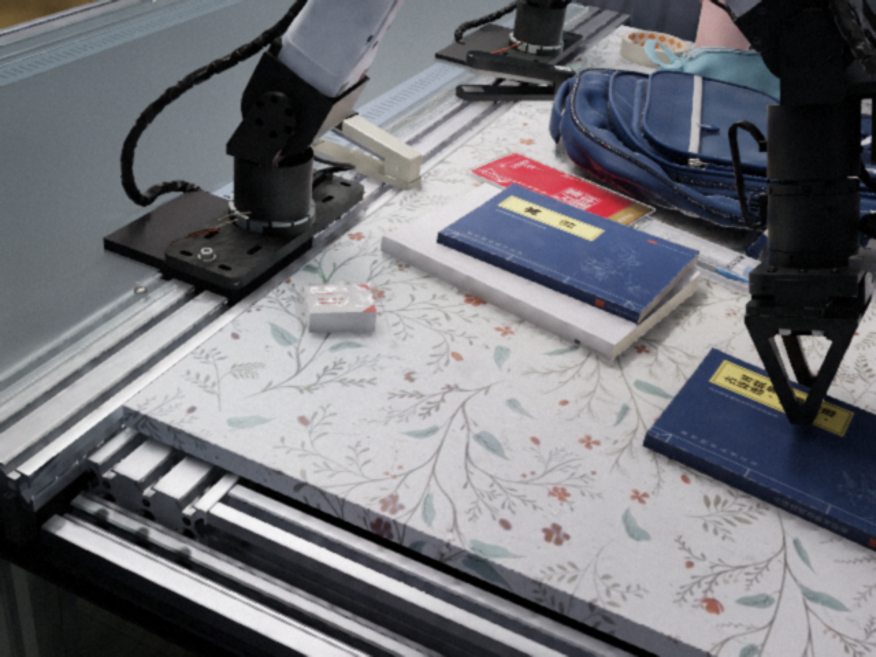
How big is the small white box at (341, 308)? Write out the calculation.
Real size ~ 6.4 cm
Endpoints: (295, 310), (383, 307)
Size in the image = sqrt((383 - 295)**2 + (310 - 307)**2) = 88 px
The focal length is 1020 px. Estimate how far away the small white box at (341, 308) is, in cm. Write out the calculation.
Depth = focal length * real size / size in the image = 1020 * 6.4 / 88 = 74.2 cm
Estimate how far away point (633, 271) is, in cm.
81.1
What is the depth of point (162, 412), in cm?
63.9
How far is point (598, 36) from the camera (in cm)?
145.0
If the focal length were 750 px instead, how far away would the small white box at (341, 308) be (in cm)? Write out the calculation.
Depth = focal length * real size / size in the image = 750 * 6.4 / 88 = 54.5 cm
